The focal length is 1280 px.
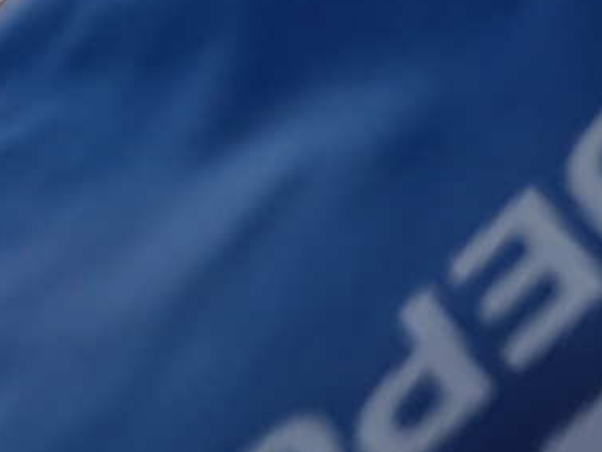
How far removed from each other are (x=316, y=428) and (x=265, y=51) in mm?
112

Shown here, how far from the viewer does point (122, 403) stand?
206 millimetres

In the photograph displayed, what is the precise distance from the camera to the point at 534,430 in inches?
6.38

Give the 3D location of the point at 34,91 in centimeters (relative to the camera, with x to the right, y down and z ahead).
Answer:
(-6.3, -3.2, 30.5)

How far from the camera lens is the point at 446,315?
180 millimetres

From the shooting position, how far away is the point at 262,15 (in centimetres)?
27.2

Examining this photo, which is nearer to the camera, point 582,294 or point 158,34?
point 582,294

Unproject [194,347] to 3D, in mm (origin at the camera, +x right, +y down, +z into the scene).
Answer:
(-17, 19, 206)

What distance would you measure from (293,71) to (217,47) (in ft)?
0.086

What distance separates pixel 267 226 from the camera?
0.738 ft

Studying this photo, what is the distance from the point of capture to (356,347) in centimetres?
18.4

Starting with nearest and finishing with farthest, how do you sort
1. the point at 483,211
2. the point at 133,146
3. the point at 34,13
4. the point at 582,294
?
the point at 582,294 < the point at 483,211 < the point at 133,146 < the point at 34,13

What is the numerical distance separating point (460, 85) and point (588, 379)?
72 millimetres

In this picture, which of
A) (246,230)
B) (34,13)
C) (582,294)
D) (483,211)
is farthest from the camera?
(34,13)

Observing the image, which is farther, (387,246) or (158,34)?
(158,34)

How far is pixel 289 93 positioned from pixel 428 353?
9.4 cm

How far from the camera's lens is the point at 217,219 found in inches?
9.37

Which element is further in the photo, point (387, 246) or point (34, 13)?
point (34, 13)

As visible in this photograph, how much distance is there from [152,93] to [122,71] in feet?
0.039

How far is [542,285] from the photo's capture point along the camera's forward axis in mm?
175

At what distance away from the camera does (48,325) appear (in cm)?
23.5

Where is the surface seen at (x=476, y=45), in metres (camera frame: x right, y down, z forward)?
(0.031, -0.032, 0.222)

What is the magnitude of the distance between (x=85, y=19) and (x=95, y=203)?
55mm
